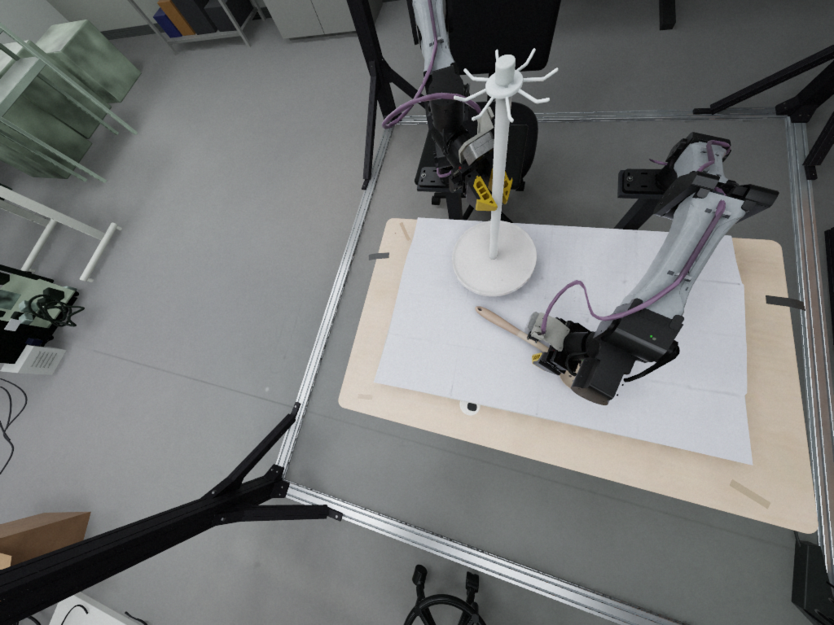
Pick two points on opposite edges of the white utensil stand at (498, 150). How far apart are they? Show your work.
Actual size ≈ 45.5 cm
Opposite edges: (482, 295), (509, 54)
Size in pixels = √((509 - 482)² + (295 - 54)²) = 243 px
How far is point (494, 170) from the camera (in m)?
0.42
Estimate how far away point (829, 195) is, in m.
1.25
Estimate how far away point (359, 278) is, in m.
1.61
